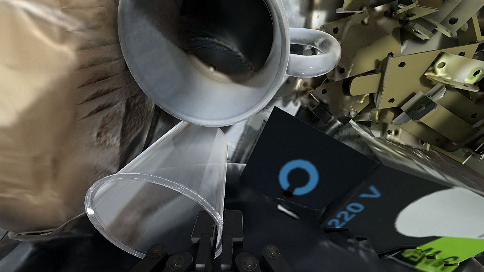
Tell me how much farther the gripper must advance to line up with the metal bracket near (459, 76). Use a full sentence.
Along where the gripper points, the separation between its tips and the metal bracket near (459, 76) is 5.9 centimeters.
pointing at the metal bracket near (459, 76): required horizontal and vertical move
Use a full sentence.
In the wrist camera view, aligning the jaws with the metal bracket near (459, 76) takes a move of 15.8 centimeters to the right and 6.5 centimeters up.
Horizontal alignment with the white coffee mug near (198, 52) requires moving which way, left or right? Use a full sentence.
Relative to the end effector, the white coffee mug near (198, 52) falls on the left.
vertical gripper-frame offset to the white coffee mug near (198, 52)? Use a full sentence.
Seen from the wrist camera, the white coffee mug near (198, 52) sits off the gripper axis vertically, at 8.0 centimeters up.
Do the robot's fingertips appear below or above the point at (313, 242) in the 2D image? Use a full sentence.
The robot's fingertips appear above the point at (313, 242) in the 2D image.
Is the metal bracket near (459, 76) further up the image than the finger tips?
Yes.
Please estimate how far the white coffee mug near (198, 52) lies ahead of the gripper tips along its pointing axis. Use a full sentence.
Moving straight along its axis, the tool tip reaches the level of the white coffee mug near (198, 52) after 8.6 centimeters.
